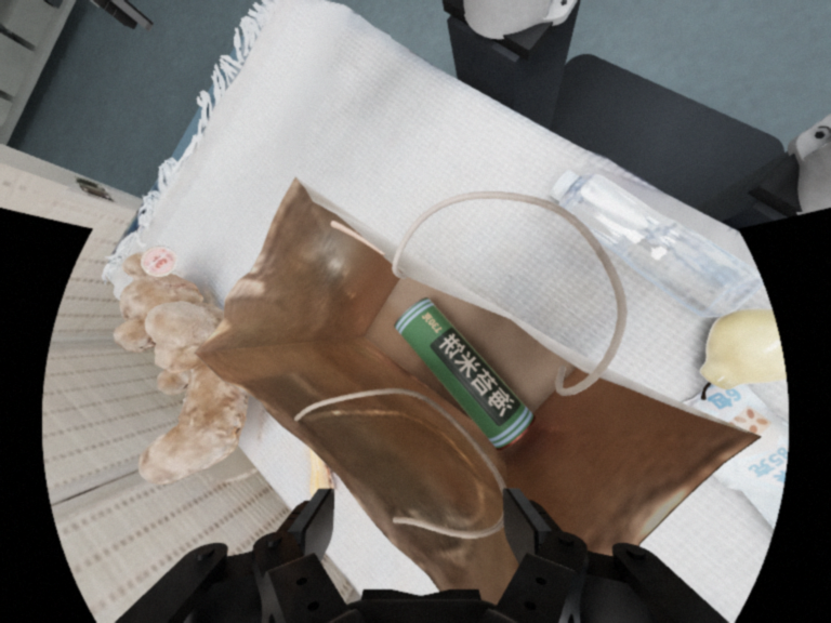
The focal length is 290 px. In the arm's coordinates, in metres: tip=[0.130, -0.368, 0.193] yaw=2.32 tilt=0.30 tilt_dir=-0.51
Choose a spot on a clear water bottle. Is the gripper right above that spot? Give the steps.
Clear water bottle: pixel (595, 199)
Going straight down, the gripper lands at: (469, 396)
Error right in the image ≈ 0.147 m
Error up in the image ≈ 0.235 m
Image right, in the arm's axes = (cos(yaw), sin(yaw)) = (cos(2.32), sin(2.32)) = (-0.681, 0.732)
Image up, in the arm's axes = (-sin(yaw), cos(yaw)) = (-0.732, -0.681)
Move = error right × image right + error up × image up = 0.147 × (-0.681, 0.732) + 0.235 × (-0.732, -0.681) = (-0.272, -0.052) m
New position = tip + move = (0.130, -0.368) + (-0.272, -0.052) = (-0.142, -0.420) m
Length of the move = √((-0.272)² + (-0.052)²) = 0.277 m
Lined up (within 0.02 m)? 0.277 ≥ 0.02, so no
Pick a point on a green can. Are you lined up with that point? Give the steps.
Green can: pixel (484, 388)
Going straight down, the gripper lands at: (469, 396)
Error right in the image ≈ 0.018 m
Error up in the image ≈ 0.011 m
Image right, in the arm's axes = (cos(yaw), sin(yaw)) = (cos(2.32), sin(2.32)) = (-0.681, 0.732)
Image up, in the arm's axes = (-sin(yaw), cos(yaw)) = (-0.732, -0.681)
Move = error right × image right + error up × image up = 0.018 × (-0.681, 0.732) + 0.011 × (-0.732, -0.681) = (-0.020, 0.006) m
New position = tip + move = (0.130, -0.368) + (-0.020, 0.006) = (0.110, -0.362) m
Length of the move = √((-0.020)² + 0.006²) = 0.021 m
Lined up (within 0.02 m)? 0.021 ≥ 0.02, so no
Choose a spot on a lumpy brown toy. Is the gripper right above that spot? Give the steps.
Lumpy brown toy: pixel (188, 446)
Going straight down, the gripper lands at: (469, 396)
Error right in the image ≈ -0.353 m
Error up in the image ≈ -0.068 m
Image right, in the arm's axes = (cos(yaw), sin(yaw)) = (cos(2.32), sin(2.32)) = (-0.681, 0.732)
Image up, in the arm's axes = (-sin(yaw), cos(yaw)) = (-0.732, -0.681)
Move = error right × image right + error up × image up = -0.353 × (-0.681, 0.732) + (-0.068) × (-0.732, -0.681) = (0.290, -0.212) m
New position = tip + move = (0.130, -0.368) + (0.290, -0.212) = (0.420, -0.580) m
Length of the move = √(0.290² + (-0.212)²) = 0.359 m
Lined up (within 0.02 m)? 0.359 ≥ 0.02, so no
